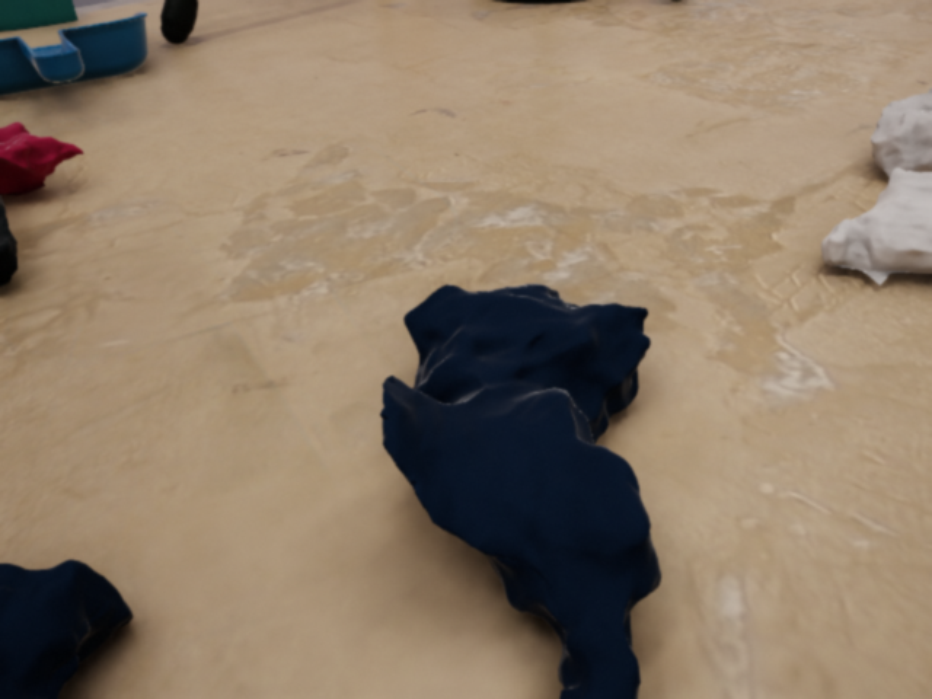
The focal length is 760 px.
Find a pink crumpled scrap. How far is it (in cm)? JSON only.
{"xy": [40, 156], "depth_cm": 25.5}
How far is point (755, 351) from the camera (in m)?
0.174
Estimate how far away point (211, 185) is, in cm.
26.7
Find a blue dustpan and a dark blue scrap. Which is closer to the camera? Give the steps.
Blue dustpan: pixel (121, 45), depth ≈ 38.0 cm
Dark blue scrap: pixel (552, 530), depth ≈ 10.7 cm
Comparison: 10.7 < 38.0
Closer to the camera: dark blue scrap
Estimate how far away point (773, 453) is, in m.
0.146
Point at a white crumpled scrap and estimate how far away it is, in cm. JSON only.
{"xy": [909, 242], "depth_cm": 19.0}
